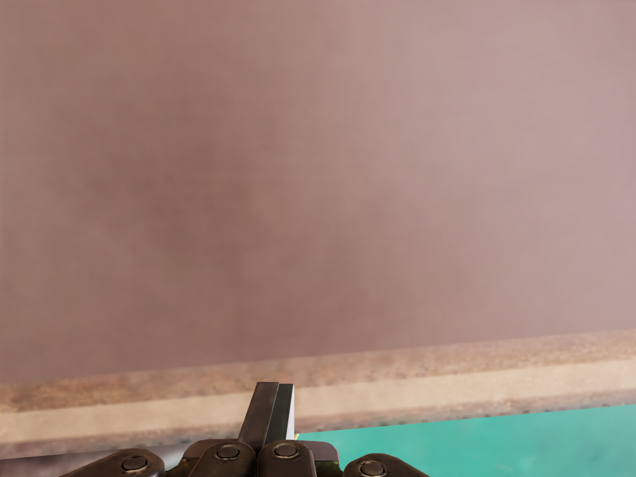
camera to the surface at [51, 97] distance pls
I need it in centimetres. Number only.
17.7

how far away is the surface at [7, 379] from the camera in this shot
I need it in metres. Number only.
0.191

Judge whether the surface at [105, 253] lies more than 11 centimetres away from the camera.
yes

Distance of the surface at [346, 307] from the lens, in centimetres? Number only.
18.8

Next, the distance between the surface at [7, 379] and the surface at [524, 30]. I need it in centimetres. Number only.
21.8

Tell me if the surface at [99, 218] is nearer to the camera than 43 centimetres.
yes

